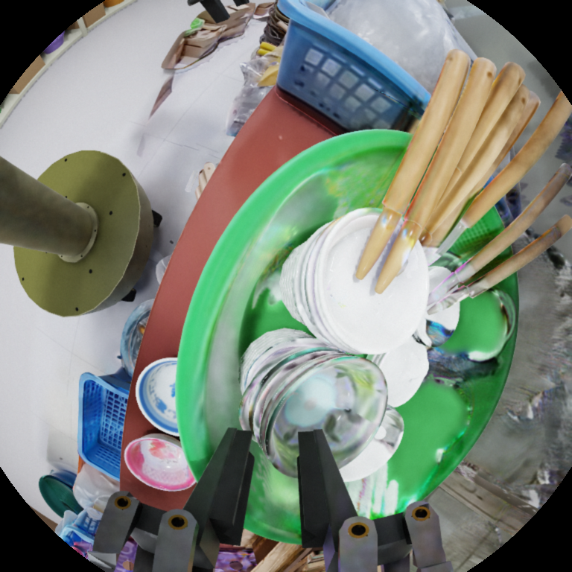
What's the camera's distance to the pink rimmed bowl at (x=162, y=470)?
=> approximately 19.3cm
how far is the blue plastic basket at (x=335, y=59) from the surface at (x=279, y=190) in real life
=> approximately 20.0cm
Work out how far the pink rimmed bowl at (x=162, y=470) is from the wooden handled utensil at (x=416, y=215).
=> approximately 36.1cm
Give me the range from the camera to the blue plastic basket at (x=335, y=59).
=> approximately 14.7cm
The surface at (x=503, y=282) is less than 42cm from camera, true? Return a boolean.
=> true
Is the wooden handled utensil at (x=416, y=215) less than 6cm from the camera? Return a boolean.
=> false
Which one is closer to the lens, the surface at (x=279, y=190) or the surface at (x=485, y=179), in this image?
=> the surface at (x=279, y=190)
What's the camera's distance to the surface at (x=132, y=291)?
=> approximately 77.9cm
